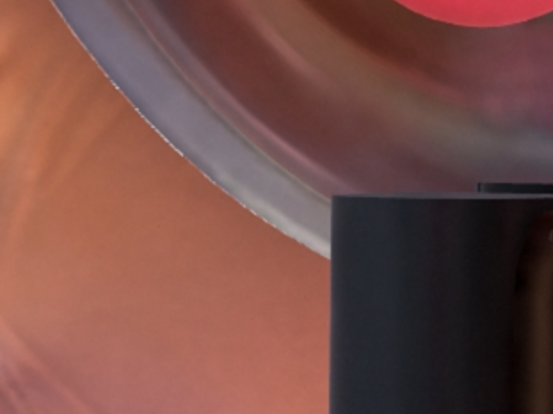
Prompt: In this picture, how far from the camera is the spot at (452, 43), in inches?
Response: 7.4

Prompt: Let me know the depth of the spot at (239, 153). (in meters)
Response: 0.135

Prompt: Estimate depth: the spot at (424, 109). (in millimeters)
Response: 180

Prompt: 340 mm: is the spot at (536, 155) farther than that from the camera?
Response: no

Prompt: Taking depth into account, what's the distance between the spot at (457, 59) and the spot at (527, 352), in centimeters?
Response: 15.0

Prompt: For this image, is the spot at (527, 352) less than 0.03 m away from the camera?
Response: no

